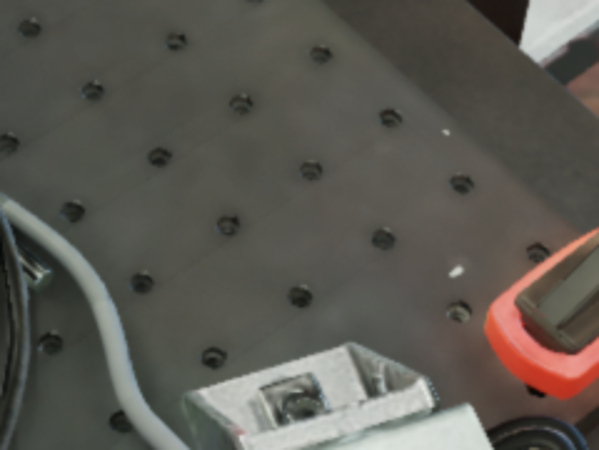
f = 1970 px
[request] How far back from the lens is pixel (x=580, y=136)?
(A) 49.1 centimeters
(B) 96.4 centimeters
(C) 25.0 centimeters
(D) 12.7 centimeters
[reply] A
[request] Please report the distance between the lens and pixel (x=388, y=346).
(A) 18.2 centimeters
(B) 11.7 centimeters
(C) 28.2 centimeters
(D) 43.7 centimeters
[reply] D
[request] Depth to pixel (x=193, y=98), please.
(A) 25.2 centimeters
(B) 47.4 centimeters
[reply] B
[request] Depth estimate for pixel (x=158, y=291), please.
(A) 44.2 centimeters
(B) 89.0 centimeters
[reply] A
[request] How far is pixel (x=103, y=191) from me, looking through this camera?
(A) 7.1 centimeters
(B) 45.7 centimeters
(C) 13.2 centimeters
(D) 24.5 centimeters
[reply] B
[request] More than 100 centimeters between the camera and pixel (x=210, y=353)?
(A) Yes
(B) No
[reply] B
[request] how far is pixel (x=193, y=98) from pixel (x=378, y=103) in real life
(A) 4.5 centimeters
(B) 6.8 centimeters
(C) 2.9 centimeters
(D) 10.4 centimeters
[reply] A
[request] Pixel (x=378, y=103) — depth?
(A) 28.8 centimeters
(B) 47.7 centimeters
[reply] B
